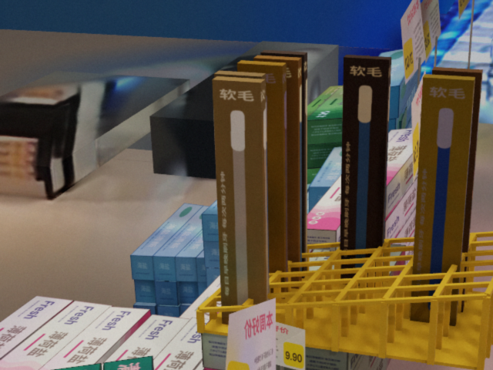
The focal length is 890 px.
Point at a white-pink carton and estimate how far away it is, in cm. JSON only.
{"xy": [39, 341], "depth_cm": 104.5}
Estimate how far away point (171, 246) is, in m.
1.473
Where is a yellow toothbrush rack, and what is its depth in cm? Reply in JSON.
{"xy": [323, 318], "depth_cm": 83.2}
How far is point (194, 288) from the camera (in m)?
1.461
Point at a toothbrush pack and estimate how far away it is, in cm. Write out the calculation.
Location: (358, 72)
Edge pixels: (361, 248), (367, 55)
Apparent size = √((367 − 361)² + (248 − 55)²) = 193 px
Physical size ≈ 19.0 cm
Depth = focal length × physical size / apparent size = 890 × 19.0 / 193 = 87.6 cm
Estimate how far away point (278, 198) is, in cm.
82.8
